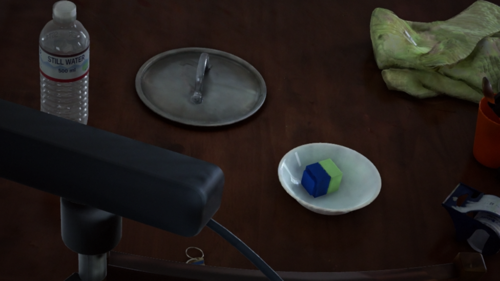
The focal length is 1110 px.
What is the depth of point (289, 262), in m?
1.37
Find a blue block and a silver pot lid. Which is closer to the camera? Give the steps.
Blue block: at (312, 183), depth ≈ 144.4 cm
Silver pot lid: at (186, 94), depth ≈ 159.5 cm
Compare the depths: 144.4 < 159.5
Answer: blue block
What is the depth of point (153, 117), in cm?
156.4
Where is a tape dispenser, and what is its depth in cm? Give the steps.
Location: (484, 222)
Edges: (465, 240), (483, 192)
Span in pixels = sqrt((483 - 465)^2 + (240 - 192)^2) = 51 px
Physical span ≈ 6.7 cm
Depth = focal length * physical span / span in pixels = 1110 * 6.7 / 51 = 145.8 cm
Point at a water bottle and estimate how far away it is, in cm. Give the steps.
Location: (65, 54)
Edges: (40, 71), (88, 72)
Span in pixels = sqrt((88 - 40)^2 + (72 - 71)^2) = 48 px
Physical span ≈ 6.3 cm
Depth = focal length * physical span / span in pixels = 1110 * 6.3 / 48 = 145.7 cm
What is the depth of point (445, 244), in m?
1.42
